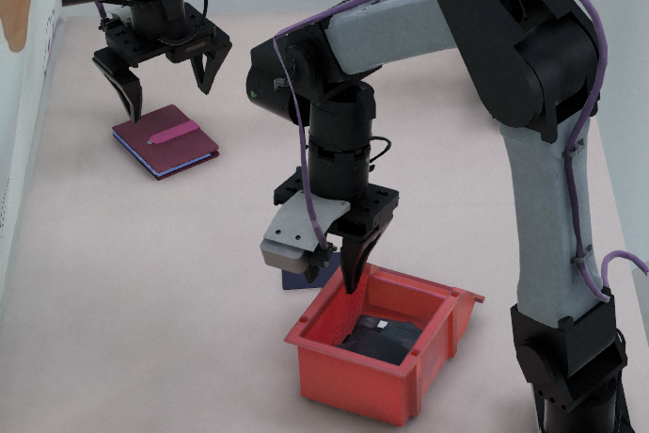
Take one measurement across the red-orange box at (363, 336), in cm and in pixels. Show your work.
True span ≈ 15.0 cm
Edges: (301, 317), (444, 362)
Span in pixels = sqrt((444 - 301)^2 + (362 - 317)^2) = 150 px
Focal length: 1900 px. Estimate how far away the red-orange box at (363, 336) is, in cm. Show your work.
Distance = focal length * true span / span in pixels = 1900 * 15.0 / 150 = 190.0 cm
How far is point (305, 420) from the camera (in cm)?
177.9
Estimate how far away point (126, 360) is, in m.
1.84
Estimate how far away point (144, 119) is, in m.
2.14
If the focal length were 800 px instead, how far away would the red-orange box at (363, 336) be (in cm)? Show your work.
Distance = focal length * true span / span in pixels = 800 * 15.0 / 150 = 80.0 cm
